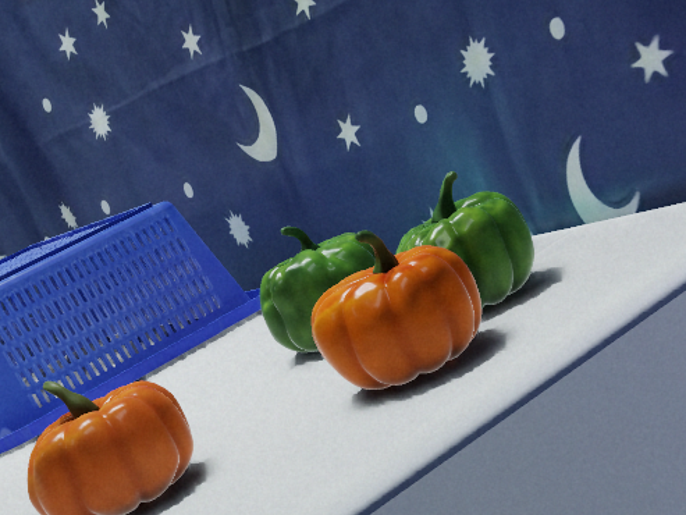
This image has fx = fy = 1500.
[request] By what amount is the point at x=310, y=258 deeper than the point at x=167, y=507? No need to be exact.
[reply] ~18cm
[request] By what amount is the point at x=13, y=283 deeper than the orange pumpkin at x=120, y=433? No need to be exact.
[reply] ~38cm
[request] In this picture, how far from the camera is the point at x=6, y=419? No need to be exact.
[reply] ~106cm
